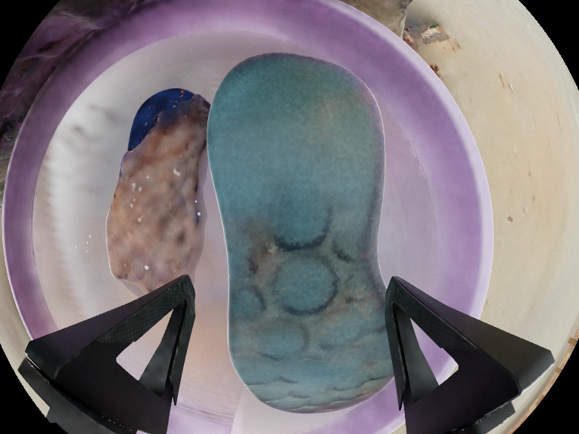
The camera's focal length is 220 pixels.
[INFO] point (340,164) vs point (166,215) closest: Point (340,164)
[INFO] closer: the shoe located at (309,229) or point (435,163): The shoe located at (309,229)
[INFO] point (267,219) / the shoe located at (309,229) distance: 21 millimetres
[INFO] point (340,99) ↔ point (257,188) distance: 65 millimetres
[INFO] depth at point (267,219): 104 millimetres
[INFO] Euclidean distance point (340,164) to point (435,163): 84 millimetres
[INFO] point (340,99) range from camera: 102 millimetres
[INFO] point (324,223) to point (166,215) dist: 103 millimetres
